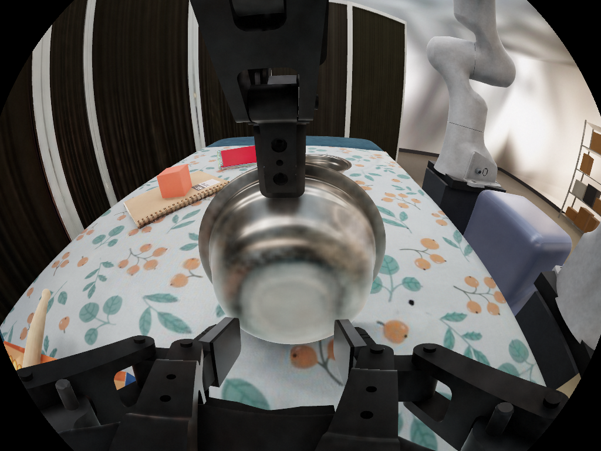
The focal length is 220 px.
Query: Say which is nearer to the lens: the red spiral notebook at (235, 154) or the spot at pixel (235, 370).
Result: The spot at pixel (235, 370)
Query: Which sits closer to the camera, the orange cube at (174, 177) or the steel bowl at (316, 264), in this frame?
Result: The steel bowl
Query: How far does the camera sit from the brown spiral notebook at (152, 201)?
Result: 36.0 centimetres
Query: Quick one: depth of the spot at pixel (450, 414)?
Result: 3.6 centimetres
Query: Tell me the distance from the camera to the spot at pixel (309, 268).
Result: 9.7 centimetres
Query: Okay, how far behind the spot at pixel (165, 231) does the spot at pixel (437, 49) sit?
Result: 4.8 centimetres
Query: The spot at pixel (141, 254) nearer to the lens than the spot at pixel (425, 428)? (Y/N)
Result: N
